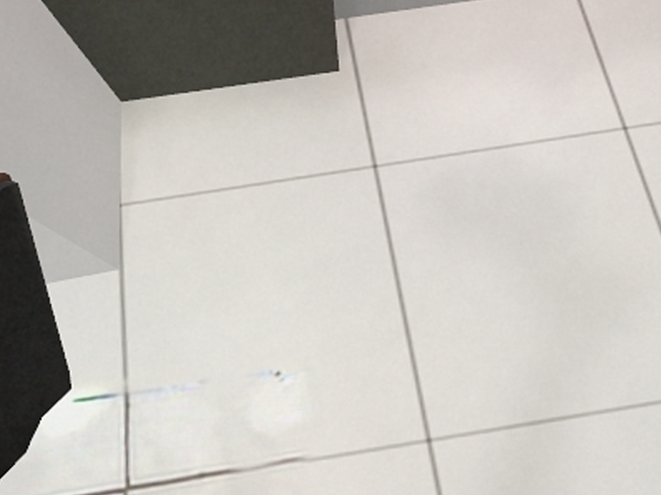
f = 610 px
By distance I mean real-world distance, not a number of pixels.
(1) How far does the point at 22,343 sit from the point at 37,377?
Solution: 5 mm
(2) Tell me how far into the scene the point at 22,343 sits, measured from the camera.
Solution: 65 mm
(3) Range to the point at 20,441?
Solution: 66 mm
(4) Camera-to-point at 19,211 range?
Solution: 64 mm
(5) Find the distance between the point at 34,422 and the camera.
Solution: 68 mm
